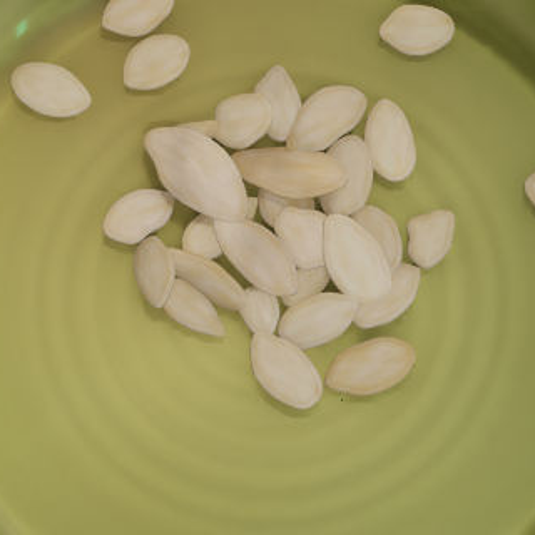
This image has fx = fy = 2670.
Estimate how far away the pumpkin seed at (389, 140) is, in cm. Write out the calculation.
Physical span: about 1.9 cm
Opposite edges: (376, 103), (403, 180)
Apparent span = sqrt((403 - 376)^2 + (180 - 103)^2) = 82 px
Distance = focal length * physical span / apparent span = 2670 * 1.9 / 82 = 61.9 cm
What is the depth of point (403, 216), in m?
0.606
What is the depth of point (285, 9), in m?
0.620
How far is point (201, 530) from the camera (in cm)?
58.8
